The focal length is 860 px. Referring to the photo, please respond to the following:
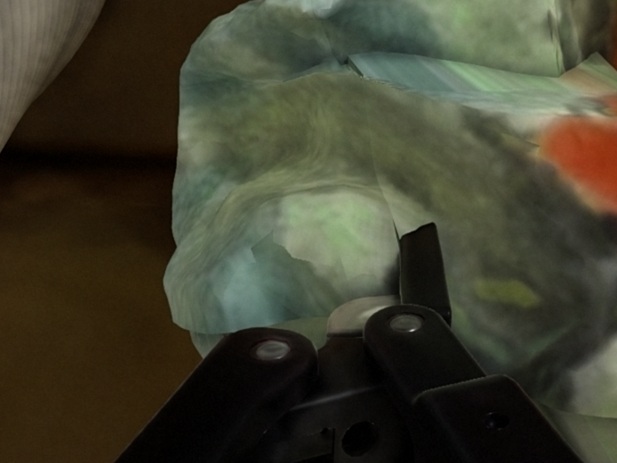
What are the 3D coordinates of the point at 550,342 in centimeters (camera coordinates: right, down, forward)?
(4.0, 1.8, 14.0)

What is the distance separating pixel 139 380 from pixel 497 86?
35.5 cm

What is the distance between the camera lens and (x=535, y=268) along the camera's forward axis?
0.465 feet

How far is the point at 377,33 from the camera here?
0.592 ft

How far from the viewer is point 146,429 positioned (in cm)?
10.3

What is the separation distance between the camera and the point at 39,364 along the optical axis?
480 mm

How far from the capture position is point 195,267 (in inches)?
7.07

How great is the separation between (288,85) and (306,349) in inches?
3.34

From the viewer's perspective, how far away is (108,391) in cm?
46.8

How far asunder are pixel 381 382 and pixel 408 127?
0.200ft

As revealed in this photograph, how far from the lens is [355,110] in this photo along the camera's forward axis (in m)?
0.169

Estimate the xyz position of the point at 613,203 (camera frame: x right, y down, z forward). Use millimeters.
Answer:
(49, -4, 134)

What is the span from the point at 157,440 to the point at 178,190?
11.9 centimetres

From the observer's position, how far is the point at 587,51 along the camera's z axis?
0.172m

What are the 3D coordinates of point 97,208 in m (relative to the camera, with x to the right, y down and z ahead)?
(-0.139, -0.015, 0.596)

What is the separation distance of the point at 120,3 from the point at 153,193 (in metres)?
0.129

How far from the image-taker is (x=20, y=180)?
2.053 feet
